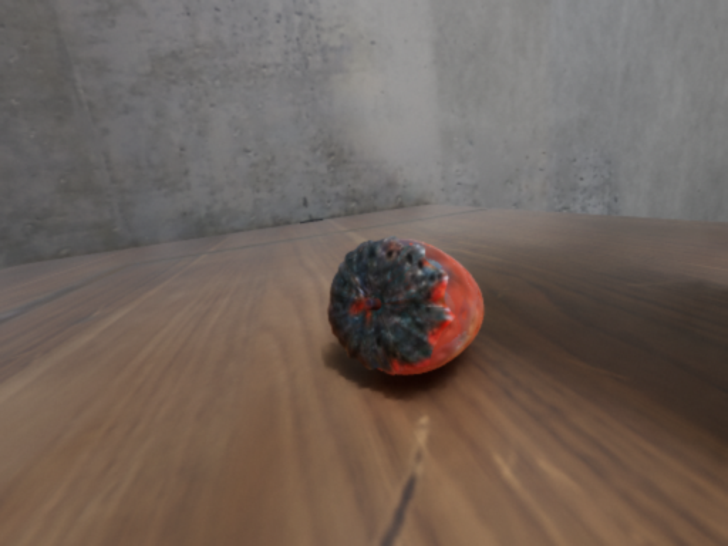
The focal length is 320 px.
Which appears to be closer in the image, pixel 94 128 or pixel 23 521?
pixel 23 521

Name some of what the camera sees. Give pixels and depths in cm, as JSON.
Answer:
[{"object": "red toy", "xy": [407, 303], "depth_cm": 7.6}]

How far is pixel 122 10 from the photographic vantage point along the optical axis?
0.505 meters

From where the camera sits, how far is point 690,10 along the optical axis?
70.7cm

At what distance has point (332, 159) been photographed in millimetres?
618

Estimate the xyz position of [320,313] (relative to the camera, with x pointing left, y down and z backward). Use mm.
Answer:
(20, 19, -149)

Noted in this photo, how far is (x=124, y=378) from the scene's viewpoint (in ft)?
0.369

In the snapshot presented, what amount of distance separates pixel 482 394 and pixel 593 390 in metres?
0.026

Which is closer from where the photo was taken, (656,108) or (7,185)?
(7,185)

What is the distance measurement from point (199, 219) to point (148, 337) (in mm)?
505

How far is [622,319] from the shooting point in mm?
109

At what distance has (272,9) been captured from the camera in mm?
546

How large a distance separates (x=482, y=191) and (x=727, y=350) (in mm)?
661

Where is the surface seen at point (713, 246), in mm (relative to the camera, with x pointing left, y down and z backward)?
(-186, -14, -171)

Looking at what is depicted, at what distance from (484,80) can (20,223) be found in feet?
2.870

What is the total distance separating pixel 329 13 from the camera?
0.564 metres

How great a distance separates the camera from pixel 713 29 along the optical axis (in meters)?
0.728

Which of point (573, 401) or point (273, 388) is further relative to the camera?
point (273, 388)
